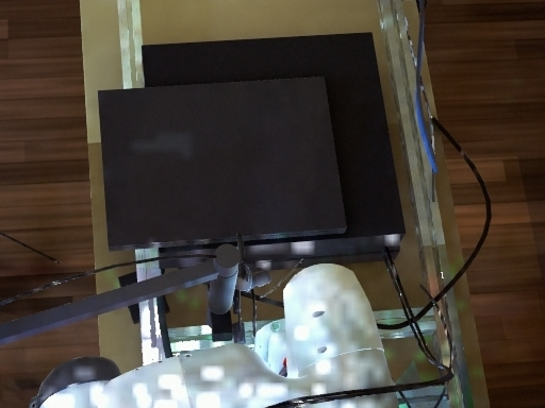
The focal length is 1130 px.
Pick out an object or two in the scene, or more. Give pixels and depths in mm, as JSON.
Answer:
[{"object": "closed laptop", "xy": [190, 136], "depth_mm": 1754}]

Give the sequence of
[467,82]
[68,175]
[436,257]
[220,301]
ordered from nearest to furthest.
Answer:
[220,301] → [436,257] → [68,175] → [467,82]

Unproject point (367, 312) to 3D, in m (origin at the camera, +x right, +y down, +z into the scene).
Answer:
(0.117, 0.134, 1.393)

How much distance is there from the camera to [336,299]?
4.519ft

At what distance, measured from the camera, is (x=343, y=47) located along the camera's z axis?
73.42 inches

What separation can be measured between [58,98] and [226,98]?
108.4cm

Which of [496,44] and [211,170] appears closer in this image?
[211,170]

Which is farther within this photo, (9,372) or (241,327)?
(9,372)

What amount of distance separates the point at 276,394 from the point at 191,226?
17.06 inches

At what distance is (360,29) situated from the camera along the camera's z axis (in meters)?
2.03

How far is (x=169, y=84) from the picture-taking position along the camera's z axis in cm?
181.1

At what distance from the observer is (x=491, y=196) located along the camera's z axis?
2773mm

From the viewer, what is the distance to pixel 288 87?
1.80 metres

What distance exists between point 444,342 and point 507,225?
3.331 feet

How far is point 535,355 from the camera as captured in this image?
2.62 metres

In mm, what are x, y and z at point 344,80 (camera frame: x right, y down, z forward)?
(117, -201, 1842)

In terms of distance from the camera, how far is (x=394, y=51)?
1.98 m

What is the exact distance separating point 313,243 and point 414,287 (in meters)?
0.22
